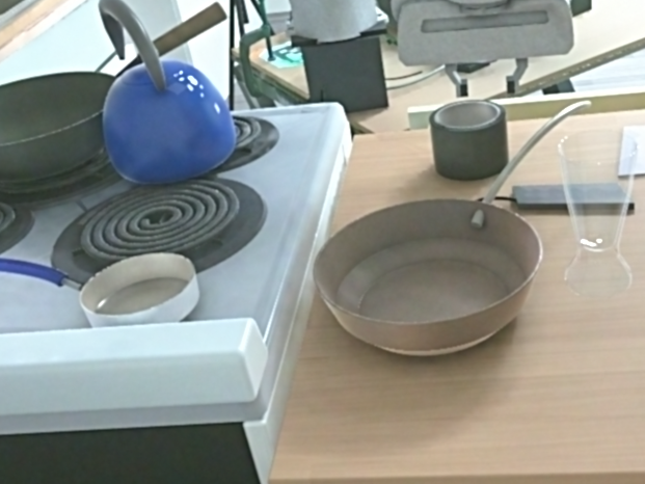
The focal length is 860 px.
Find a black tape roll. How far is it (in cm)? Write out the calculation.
Pixel: (466, 123)
Endpoints: (431, 142), (507, 137)
Apparent size = √((507 - 431)² + (142 - 137)²) = 76 px
True size ≈ 9.1 cm
Distance = focal length × true size / apparent size = 860 × 9.1 / 76 = 103.0 cm
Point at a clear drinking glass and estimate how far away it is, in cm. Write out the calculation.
Pixel: (591, 159)
Endpoints: (598, 129), (598, 297)
Apparent size = 297 - 129 = 168 px
True size ≈ 15.4 cm
Distance = focal length × true size / apparent size = 860 × 15.4 / 168 = 78.8 cm
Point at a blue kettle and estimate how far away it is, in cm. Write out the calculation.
Pixel: (192, 113)
Endpoints: (110, 89), (215, 85)
Apparent size = √((215 - 110)² + (89 - 85)²) = 105 px
True size ≈ 11.9 cm
Distance = focal length × true size / apparent size = 860 × 11.9 / 105 = 97.5 cm
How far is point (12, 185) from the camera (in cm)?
106.3
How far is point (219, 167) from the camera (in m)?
1.06
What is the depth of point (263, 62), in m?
1.88
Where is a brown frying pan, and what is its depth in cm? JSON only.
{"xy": [410, 289], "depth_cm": 83.9}
